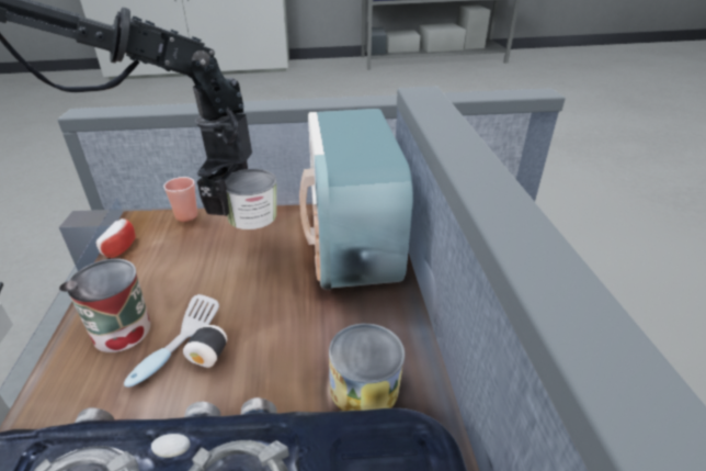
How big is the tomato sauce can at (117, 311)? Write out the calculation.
Actual span: about 9.5 cm
Edge pixels: (88, 264), (137, 343)
Apparent span = sqrt((137 - 88)^2 + (343 - 264)^2) = 93 px
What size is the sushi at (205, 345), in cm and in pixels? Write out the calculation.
Actual span: about 4.0 cm
Edge pixels: (194, 363), (218, 327)
Apparent span = sqrt((218 - 194)^2 + (363 - 327)^2) = 43 px
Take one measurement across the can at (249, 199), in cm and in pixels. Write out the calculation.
Actual span: about 5.7 cm
Edge pixels: (228, 199), (275, 199)
Apparent span = 275 - 228 = 47 px
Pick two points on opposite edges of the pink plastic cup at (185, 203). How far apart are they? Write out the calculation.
Actual span: about 6.5 cm
Edge pixels: (176, 178), (191, 220)
Apparent span = sqrt((191 - 176)^2 + (220 - 178)^2) = 45 px
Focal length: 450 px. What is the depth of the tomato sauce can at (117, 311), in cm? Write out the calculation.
Depth = focal length * actual span / apparent span = 450 * 9.5 / 93 = 46.0 cm
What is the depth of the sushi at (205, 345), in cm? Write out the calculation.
Depth = focal length * actual span / apparent span = 450 * 4.0 / 43 = 41.9 cm
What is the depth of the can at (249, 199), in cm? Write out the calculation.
Depth = focal length * actual span / apparent span = 450 * 5.7 / 47 = 54.6 cm
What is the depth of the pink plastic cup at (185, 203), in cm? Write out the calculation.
Depth = focal length * actual span / apparent span = 450 * 6.5 / 45 = 65.0 cm
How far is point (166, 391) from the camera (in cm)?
42.1
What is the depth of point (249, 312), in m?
0.503
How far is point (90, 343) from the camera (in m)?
0.474
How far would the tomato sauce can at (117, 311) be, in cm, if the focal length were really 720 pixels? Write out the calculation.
Depth = focal length * actual span / apparent span = 720 * 9.5 / 93 = 73.5 cm
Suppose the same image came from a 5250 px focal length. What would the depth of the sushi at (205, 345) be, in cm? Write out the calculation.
Depth = focal length * actual span / apparent span = 5250 * 4.0 / 43 = 488.4 cm
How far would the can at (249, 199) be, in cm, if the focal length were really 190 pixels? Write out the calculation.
Depth = focal length * actual span / apparent span = 190 * 5.7 / 47 = 23.0 cm
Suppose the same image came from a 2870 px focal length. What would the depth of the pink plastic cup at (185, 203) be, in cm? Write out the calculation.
Depth = focal length * actual span / apparent span = 2870 * 6.5 / 45 = 414.6 cm
